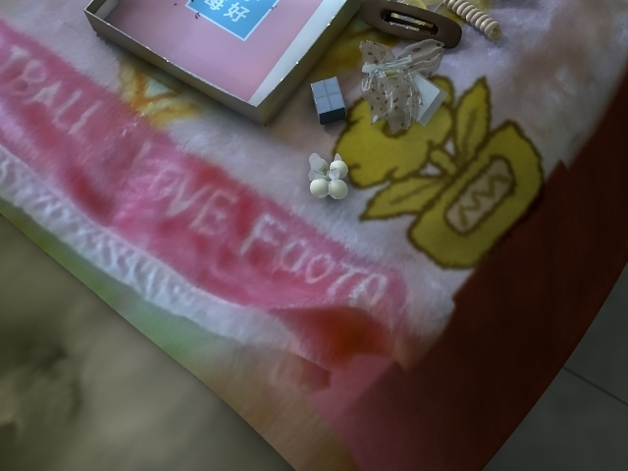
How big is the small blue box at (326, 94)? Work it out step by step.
Real span ≈ 4.5 cm
Endpoints: (322, 80), (334, 121)
Span in the image = √((334 - 322)² + (121 - 80)²) = 43 px
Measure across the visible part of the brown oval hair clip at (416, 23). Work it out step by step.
Real span ≈ 11.4 cm
Endpoints: (359, 7), (461, 36)
Span in the image = √((461 - 359)² + (36 - 7)²) = 106 px
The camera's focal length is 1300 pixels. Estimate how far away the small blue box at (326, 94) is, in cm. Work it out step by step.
Distance = focal length · real span / span in the image = 1300 · 4.5 / 43 = 136.0 cm
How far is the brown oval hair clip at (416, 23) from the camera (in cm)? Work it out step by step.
Distance = focal length · real span / span in the image = 1300 · 11.4 / 106 = 139.8 cm
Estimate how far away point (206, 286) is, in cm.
128.4
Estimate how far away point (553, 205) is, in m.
1.39
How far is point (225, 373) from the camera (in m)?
1.24
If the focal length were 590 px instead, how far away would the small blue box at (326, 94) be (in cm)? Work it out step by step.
Distance = focal length · real span / span in the image = 590 · 4.5 / 43 = 61.7 cm
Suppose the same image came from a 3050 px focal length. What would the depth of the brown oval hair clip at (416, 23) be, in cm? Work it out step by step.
Distance = focal length · real span / span in the image = 3050 · 11.4 / 106 = 328.0 cm
